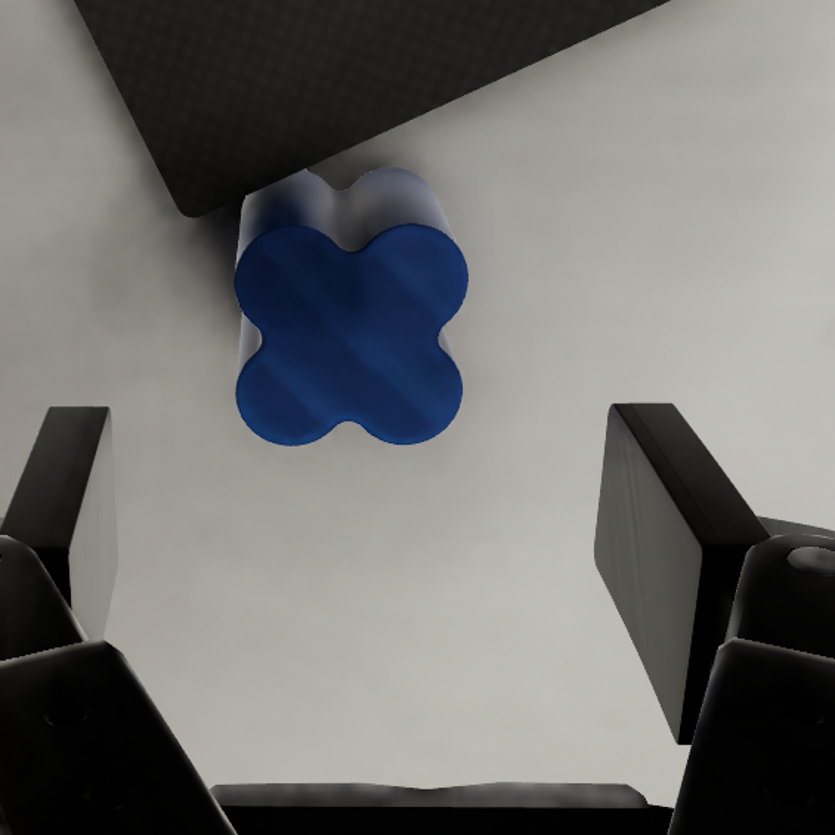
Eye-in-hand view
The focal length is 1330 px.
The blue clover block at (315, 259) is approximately three centimetres in width.
